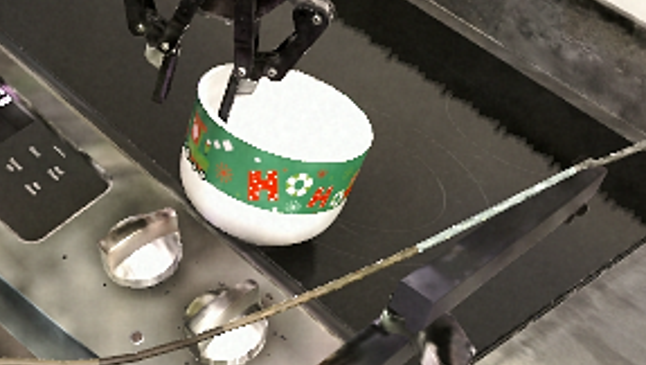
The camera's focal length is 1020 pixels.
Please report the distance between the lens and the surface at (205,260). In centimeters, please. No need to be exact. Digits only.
68
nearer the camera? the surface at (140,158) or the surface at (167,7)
surface at (140,158)
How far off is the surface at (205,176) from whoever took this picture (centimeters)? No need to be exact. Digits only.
66
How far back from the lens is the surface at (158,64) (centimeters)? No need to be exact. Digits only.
67
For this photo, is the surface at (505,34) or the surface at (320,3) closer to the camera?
surface at (320,3)
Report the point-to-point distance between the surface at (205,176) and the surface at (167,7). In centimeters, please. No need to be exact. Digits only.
35
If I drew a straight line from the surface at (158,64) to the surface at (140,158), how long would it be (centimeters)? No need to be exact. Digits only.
10
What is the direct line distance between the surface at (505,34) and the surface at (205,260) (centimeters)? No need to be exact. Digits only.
61
